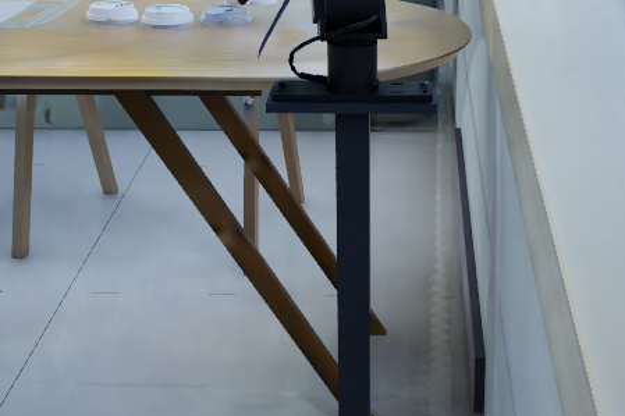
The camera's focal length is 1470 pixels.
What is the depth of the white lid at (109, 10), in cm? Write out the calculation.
Real span: about 7.3 cm
Endpoints: (89, 10), (136, 10)
Apparent span = 136 - 89 = 47 px
Depth = focal length * real span / apparent span = 1470 * 7.3 / 47 = 228.3 cm
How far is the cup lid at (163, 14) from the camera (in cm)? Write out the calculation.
Real span: about 7.4 cm
Endpoints: (143, 14), (191, 14)
Apparent span = 191 - 143 = 48 px
Depth = focal length * real span / apparent span = 1470 * 7.4 / 48 = 226.6 cm
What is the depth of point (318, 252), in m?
2.557
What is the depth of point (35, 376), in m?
2.452
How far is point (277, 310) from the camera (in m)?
2.201
